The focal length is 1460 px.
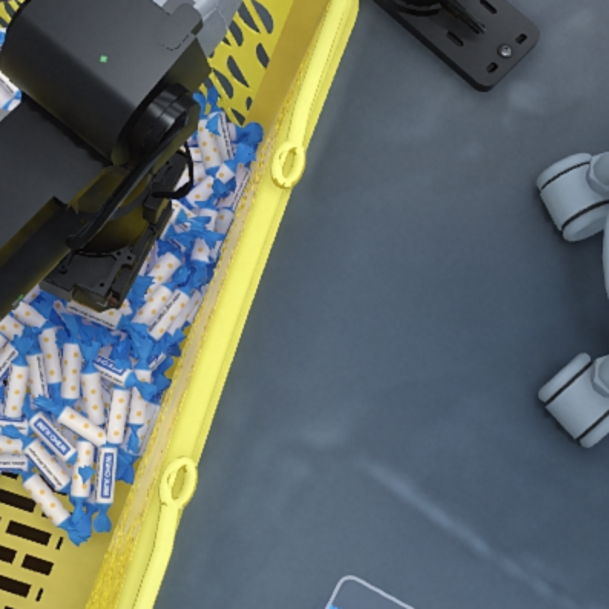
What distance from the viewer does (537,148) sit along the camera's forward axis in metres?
1.07

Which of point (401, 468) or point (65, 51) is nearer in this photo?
point (65, 51)

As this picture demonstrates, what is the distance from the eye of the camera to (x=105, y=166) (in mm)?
669

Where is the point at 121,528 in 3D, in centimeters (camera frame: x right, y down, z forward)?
(-10.6, 13.0, 86.0)

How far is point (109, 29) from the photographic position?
24.52 inches

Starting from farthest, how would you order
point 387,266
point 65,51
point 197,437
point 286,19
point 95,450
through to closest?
point 387,266
point 95,450
point 286,19
point 197,437
point 65,51

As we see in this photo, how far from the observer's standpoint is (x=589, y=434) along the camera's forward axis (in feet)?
3.17

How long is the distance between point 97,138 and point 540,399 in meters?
0.45

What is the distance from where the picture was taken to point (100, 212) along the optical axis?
2.166 ft

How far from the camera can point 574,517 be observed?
98.2cm

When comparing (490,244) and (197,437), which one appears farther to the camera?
(490,244)

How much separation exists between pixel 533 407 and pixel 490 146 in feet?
0.65

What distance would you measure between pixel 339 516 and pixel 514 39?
38.0 centimetres

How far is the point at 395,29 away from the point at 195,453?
1.510 feet

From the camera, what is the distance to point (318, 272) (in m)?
1.01

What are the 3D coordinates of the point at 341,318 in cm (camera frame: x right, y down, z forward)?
(2.5, 0.9, 100.7)

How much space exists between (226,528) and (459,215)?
0.915 ft

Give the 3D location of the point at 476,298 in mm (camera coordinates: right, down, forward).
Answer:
(121, -4, 1024)

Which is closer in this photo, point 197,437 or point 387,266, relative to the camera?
point 197,437

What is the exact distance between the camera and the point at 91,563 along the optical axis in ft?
3.05

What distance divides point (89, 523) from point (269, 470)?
12.1 cm

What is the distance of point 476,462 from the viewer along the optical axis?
0.99 m

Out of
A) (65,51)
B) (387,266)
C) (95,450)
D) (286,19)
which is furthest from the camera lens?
(387,266)
